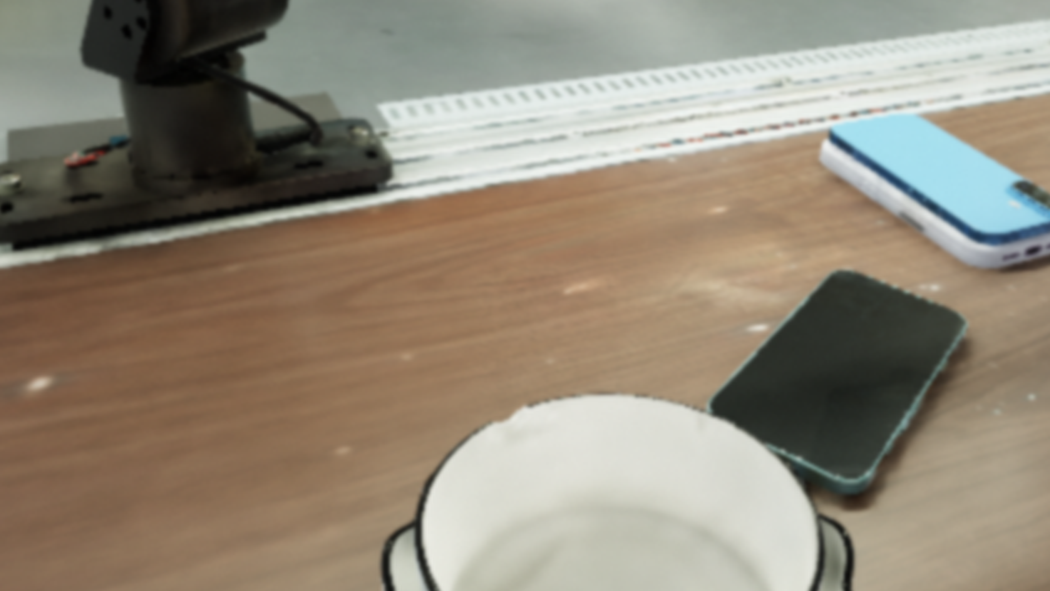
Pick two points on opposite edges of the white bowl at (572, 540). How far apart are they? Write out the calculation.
Actual span ≈ 10.5 cm
Edge pixels: (419, 588), (821, 588)
Span in the image = 821 − 419 = 402 px
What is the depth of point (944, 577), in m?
0.38
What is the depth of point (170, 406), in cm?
43.3
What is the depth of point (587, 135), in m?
0.69
